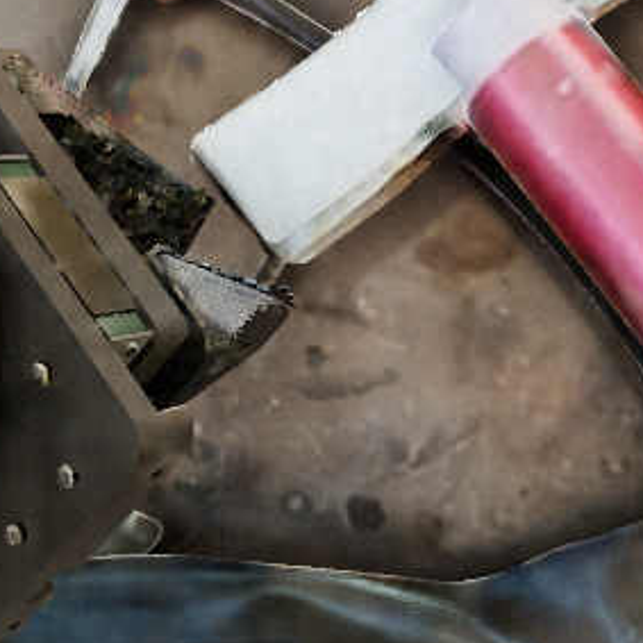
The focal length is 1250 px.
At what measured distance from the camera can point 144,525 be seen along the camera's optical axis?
307mm

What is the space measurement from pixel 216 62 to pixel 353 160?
0.237 feet

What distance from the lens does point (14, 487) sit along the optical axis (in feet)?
0.65

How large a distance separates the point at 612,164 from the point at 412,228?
6.6cm

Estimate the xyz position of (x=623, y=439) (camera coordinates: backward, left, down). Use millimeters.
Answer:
(-286, -68, 27)

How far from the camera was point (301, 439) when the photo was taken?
1.024 feet

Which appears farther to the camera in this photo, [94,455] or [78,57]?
[78,57]

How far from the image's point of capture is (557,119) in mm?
255

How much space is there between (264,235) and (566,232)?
6.6 cm

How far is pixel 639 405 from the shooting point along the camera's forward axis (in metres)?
0.28

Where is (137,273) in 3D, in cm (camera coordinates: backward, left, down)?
(-20.7, 3.1, -0.8)

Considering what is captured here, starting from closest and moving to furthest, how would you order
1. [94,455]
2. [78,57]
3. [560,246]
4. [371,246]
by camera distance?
[94,455]
[560,246]
[371,246]
[78,57]

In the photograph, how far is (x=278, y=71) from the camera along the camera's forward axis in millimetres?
321

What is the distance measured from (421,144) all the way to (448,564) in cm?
9.9

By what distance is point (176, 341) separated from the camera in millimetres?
207

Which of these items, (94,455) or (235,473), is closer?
(94,455)

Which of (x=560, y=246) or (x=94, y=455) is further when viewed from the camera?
(x=560, y=246)

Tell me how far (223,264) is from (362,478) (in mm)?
66

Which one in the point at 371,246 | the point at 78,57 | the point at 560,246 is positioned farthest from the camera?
the point at 78,57

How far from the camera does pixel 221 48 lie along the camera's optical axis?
32.7cm

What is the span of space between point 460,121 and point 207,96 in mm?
82

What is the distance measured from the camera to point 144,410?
18.7cm

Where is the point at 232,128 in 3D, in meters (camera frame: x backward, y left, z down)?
(-0.283, 0.020, -0.044)
